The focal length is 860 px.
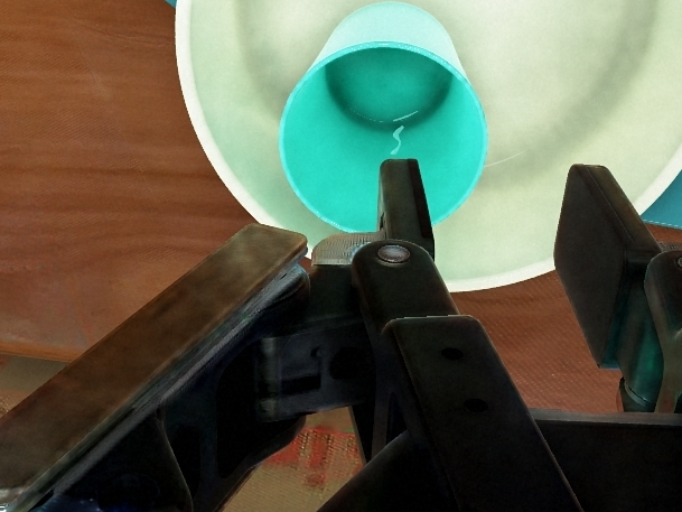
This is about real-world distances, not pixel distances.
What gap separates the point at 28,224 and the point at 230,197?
0.243 ft

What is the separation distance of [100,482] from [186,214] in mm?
213

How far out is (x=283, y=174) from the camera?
0.24m

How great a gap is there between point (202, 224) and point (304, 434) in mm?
103

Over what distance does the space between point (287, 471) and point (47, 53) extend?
0.571 ft

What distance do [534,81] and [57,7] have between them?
14.6 cm

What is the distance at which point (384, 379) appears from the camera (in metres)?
0.10

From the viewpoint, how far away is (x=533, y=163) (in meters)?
0.26

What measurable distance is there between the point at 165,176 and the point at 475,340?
0.663 ft

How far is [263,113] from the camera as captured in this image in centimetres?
25.3

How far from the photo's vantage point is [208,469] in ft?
0.36

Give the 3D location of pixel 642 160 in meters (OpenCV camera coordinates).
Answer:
(0.075, -0.024, 0.219)

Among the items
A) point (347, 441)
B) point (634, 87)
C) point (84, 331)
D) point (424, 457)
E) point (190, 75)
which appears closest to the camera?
point (424, 457)

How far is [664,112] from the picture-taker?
218mm

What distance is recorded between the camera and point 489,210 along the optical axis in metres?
0.26

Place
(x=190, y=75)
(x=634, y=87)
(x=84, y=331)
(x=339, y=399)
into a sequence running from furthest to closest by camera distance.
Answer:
1. (x=84, y=331)
2. (x=634, y=87)
3. (x=190, y=75)
4. (x=339, y=399)

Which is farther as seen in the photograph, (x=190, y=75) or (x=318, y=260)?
(x=190, y=75)

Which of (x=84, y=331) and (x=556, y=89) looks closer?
(x=556, y=89)

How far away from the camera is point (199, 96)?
0.684 feet

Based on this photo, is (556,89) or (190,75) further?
(556,89)

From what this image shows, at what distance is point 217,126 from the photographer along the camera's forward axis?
21.7cm

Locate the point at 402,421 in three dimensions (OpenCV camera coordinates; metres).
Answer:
(0.007, 0.020, 0.103)

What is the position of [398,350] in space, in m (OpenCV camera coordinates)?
(0.006, 0.011, 0.098)
